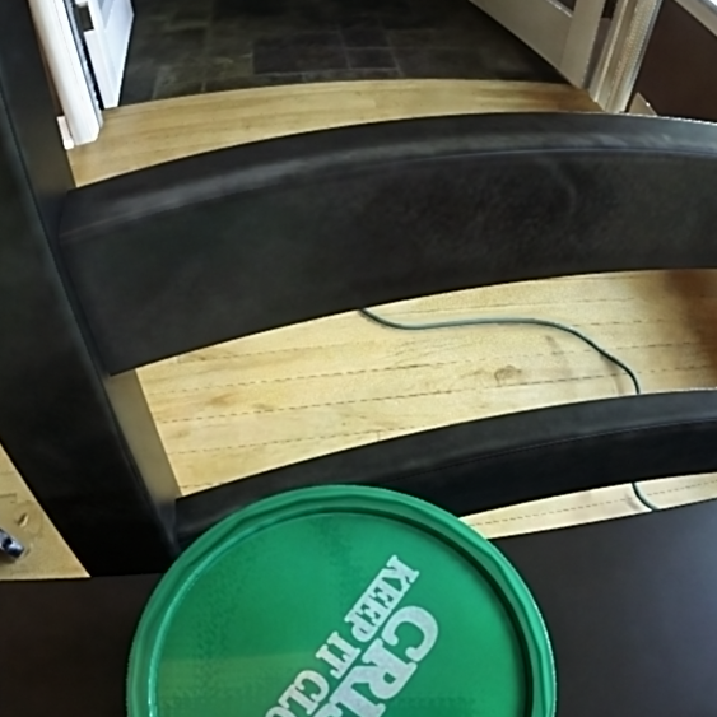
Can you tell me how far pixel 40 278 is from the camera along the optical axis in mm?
118

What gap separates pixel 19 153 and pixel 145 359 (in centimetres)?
6.7

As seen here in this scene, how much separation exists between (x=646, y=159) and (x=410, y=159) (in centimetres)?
7.0

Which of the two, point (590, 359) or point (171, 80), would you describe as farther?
point (171, 80)

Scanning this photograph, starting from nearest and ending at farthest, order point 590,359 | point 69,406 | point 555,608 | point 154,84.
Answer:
point 69,406, point 555,608, point 590,359, point 154,84

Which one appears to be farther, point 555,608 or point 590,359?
point 590,359

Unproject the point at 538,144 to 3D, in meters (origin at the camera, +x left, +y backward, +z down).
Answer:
(-0.046, -0.147, -0.055)

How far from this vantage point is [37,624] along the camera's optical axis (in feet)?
0.544

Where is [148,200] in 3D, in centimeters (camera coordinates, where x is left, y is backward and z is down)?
(4.6, -12.8, -3.6)

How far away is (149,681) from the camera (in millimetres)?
104

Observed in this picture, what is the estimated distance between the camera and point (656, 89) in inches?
61.29

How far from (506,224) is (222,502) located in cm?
13.9

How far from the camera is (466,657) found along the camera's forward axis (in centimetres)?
11.3

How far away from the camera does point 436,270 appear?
0.545ft

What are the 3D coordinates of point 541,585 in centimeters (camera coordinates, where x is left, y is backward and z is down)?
(-6.0, -18.2, 7.2)

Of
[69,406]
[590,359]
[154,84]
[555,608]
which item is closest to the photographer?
[69,406]

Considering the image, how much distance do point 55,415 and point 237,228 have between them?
0.223ft

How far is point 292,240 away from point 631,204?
9.9cm

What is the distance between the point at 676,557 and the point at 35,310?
21.1cm

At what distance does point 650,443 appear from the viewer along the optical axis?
10.04 inches

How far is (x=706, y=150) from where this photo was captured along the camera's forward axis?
0.156 m

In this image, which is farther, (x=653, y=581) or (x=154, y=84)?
(x=154, y=84)

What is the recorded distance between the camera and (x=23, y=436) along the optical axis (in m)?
0.148
